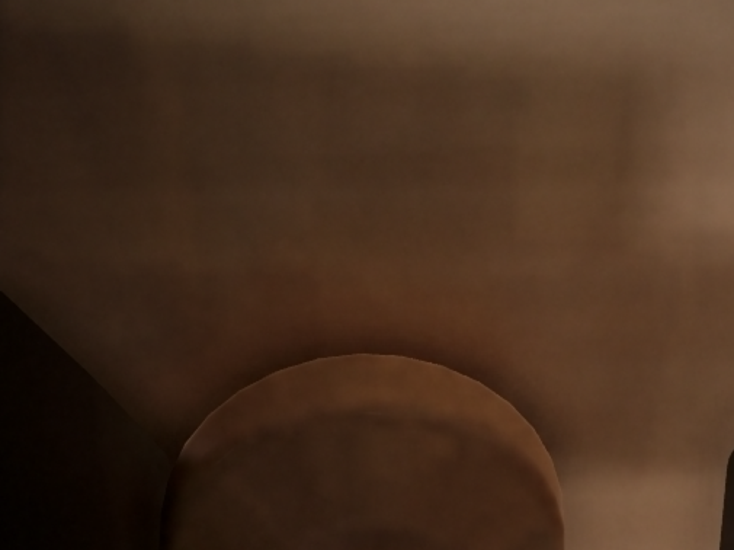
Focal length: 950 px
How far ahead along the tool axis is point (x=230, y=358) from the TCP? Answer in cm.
I'd say 1.2 centimetres.
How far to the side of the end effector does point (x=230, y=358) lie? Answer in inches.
Close to 0.9 inches to the left.
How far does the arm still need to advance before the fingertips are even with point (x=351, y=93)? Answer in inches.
Estimated 0.3 inches.
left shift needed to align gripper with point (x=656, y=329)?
no
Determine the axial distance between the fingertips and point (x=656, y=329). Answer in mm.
Close to 16 millimetres.
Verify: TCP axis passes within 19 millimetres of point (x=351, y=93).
no
